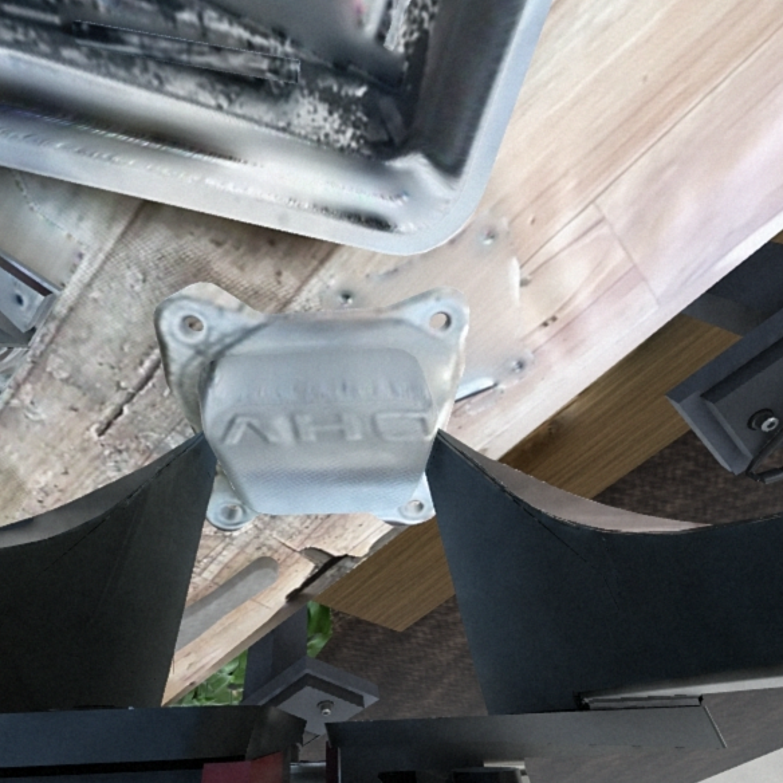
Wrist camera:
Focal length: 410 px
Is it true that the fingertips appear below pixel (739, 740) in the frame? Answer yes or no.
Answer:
No.
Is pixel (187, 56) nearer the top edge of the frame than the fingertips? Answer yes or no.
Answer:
Yes.
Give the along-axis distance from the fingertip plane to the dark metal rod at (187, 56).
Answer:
Roughly 11.8 cm ahead of the tips.
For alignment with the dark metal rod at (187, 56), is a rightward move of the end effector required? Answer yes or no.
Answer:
No.
